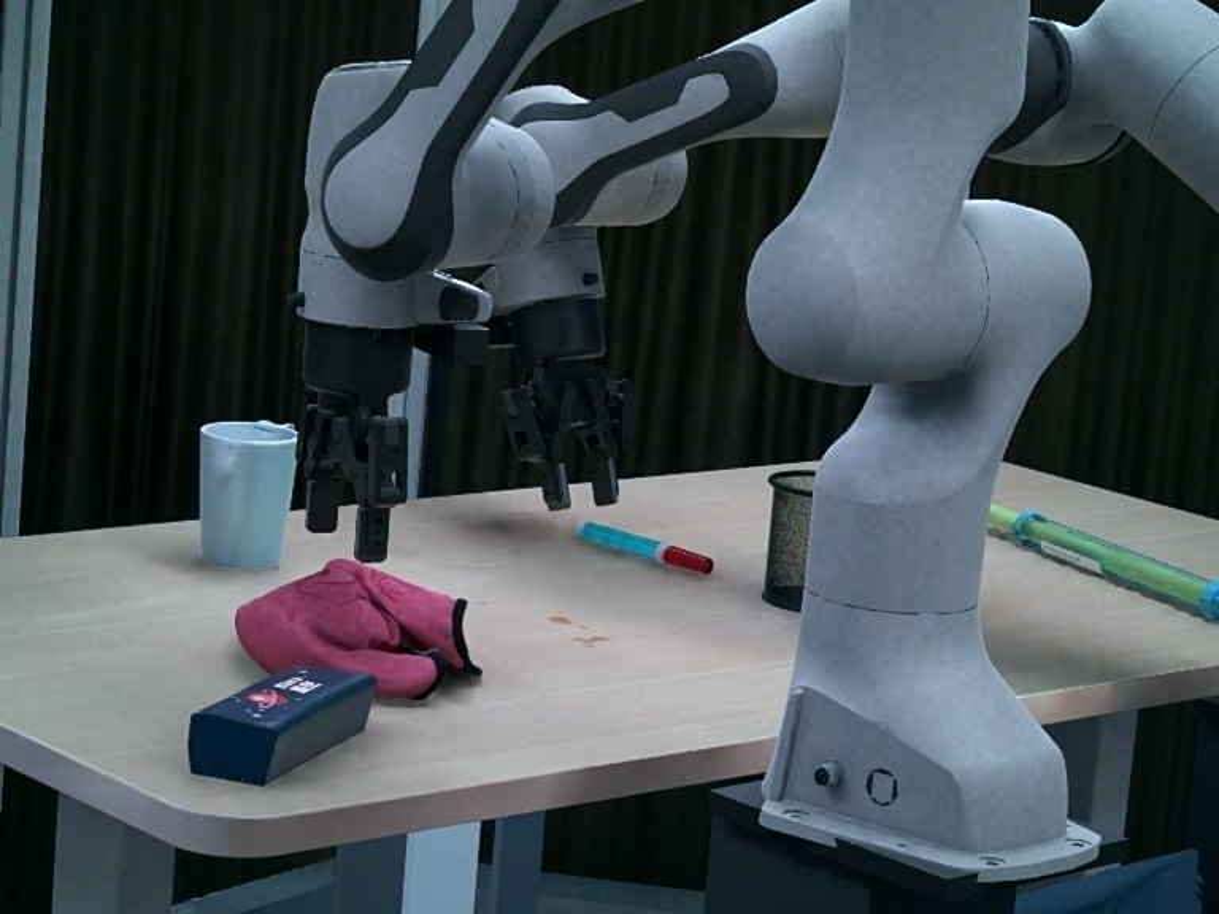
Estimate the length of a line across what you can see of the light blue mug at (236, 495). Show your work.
Actual span ≈ 7.1 cm
Opposite edges: (199, 495), (291, 495)
Apparent span = 291 − 199 = 92 px
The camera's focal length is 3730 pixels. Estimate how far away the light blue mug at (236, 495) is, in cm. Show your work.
Depth = focal length × actual span ÷ apparent span = 3730 × 7.1 ÷ 92 = 287.9 cm
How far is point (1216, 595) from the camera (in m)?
2.996
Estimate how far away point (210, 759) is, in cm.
233.7
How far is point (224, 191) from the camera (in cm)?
344.5
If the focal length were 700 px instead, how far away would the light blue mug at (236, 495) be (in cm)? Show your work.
Depth = focal length × actual span ÷ apparent span = 700 × 7.1 ÷ 92 = 54.0 cm
